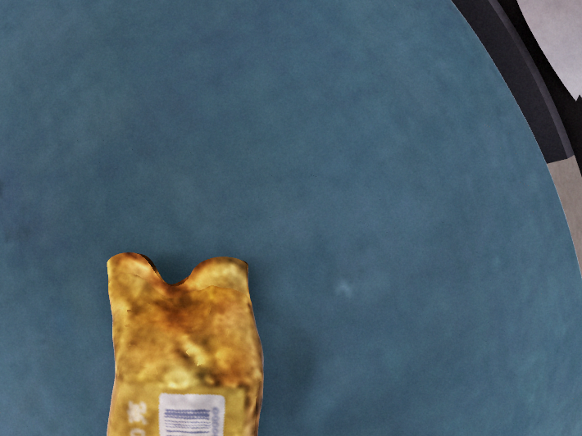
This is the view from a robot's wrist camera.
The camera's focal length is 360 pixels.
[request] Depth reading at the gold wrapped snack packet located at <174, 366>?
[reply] about 0.095 m
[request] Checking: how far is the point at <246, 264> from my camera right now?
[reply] about 0.123 m
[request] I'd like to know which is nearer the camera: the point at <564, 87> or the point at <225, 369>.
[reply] the point at <225, 369>
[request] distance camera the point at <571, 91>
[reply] about 0.170 m
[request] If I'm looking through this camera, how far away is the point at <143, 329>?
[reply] about 0.104 m
